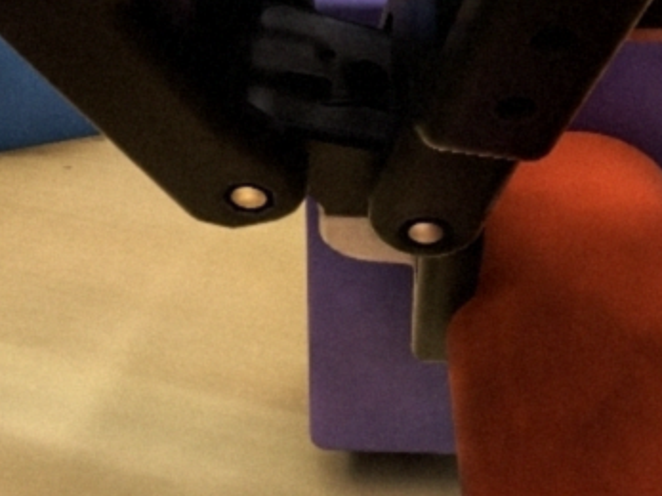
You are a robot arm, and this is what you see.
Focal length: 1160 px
What's the camera depth reading for the surface at (414, 172)?
Approximately 113 mm
Tell me whether the surface at (304, 161) is closer to the camera than the surface at (485, 39). True or false?
False
Quick one: depth of the surface at (403, 212)?
Approximately 120 mm
i need the depth for the surface at (435, 466)
Approximately 200 mm
the depth at the surface at (6, 409)?
Approximately 214 mm
